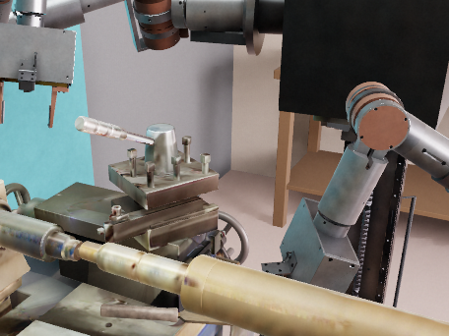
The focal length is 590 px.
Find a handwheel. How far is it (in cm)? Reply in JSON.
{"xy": [244, 243], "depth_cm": 115.4}
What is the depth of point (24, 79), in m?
0.905
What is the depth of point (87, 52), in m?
2.248
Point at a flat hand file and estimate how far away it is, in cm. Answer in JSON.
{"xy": [133, 313], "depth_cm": 79.5}
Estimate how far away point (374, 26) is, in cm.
99.5
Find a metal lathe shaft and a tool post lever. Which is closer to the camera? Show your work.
Metal lathe shaft: at (162, 271), depth ≈ 67.6 cm
Tool post lever: at (158, 136), depth ≈ 82.4 cm
Compare the depths: 67.6 < 82.4
Answer: metal lathe shaft
